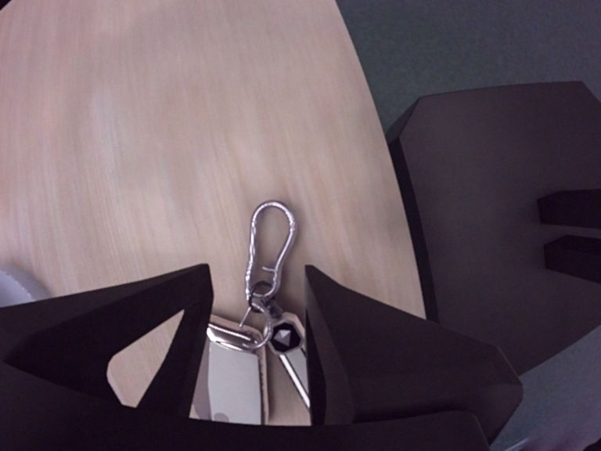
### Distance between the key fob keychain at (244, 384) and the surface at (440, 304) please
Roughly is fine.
approx. 18 in

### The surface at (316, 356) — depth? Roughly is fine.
approx. 3 in

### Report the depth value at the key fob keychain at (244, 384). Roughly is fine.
approx. 5 in

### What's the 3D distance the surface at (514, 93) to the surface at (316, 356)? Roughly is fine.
approx. 25 in

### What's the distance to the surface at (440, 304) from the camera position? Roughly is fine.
approx. 19 in

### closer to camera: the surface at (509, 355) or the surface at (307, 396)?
the surface at (307, 396)

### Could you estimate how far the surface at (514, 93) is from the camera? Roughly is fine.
approx. 18 in

